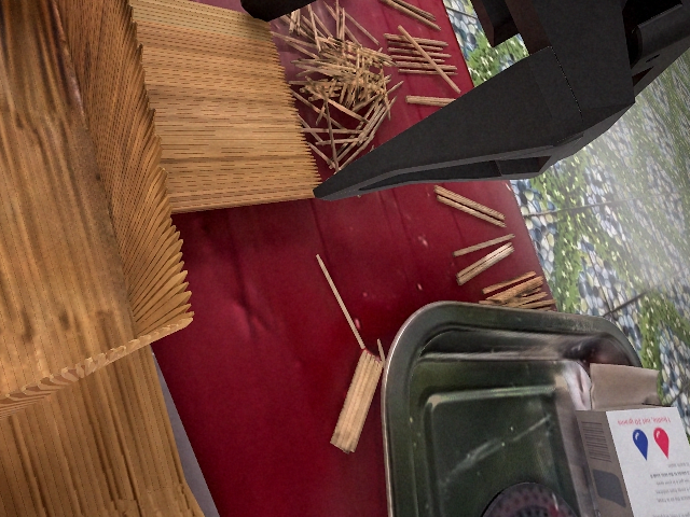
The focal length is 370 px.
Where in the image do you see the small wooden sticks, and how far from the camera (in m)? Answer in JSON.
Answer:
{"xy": [516, 301], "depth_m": 0.215}

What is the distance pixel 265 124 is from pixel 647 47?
0.348 ft

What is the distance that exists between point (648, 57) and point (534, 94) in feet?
0.08

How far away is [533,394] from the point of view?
0.669ft

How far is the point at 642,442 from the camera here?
198 millimetres

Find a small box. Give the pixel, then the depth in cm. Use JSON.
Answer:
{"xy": [622, 467], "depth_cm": 19.2}

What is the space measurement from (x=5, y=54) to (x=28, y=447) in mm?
111

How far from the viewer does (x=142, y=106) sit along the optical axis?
0.210 feet

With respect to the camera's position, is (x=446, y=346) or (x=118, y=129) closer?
(x=118, y=129)

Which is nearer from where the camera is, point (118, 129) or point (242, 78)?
point (118, 129)

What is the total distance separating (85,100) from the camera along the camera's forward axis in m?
0.11

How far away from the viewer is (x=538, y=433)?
0.648ft

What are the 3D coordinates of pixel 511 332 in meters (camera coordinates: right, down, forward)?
(0.076, 0.034, 0.177)

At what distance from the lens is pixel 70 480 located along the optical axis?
8.9cm

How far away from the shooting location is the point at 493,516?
16.3 centimetres

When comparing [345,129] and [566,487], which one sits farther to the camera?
[566,487]

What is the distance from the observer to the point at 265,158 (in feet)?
0.43

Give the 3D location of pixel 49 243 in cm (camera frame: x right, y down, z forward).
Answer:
(-8.2, -0.4, 9.9)

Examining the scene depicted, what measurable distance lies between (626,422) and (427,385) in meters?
0.12
